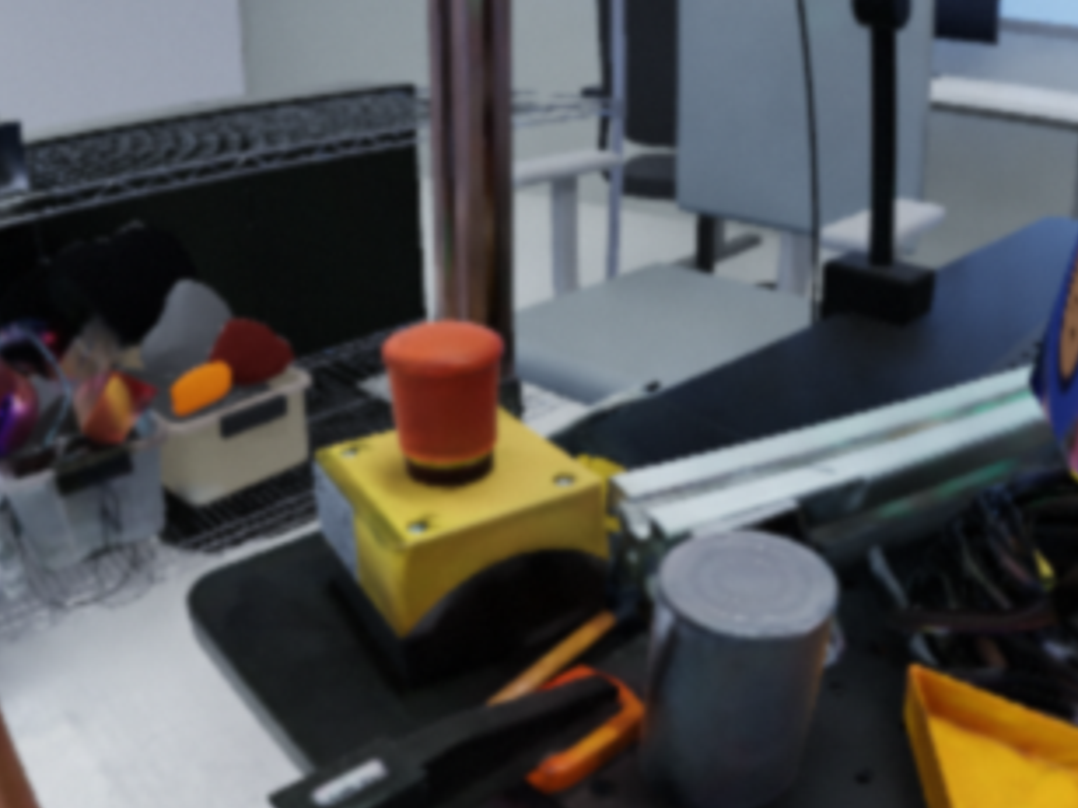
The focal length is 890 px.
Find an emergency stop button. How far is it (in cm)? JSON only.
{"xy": [446, 550], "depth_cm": 25.5}
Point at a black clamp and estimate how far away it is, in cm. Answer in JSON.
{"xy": [470, 760], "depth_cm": 19.8}
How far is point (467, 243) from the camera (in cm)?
37.1
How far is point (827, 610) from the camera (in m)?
0.18
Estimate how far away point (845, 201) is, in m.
1.26
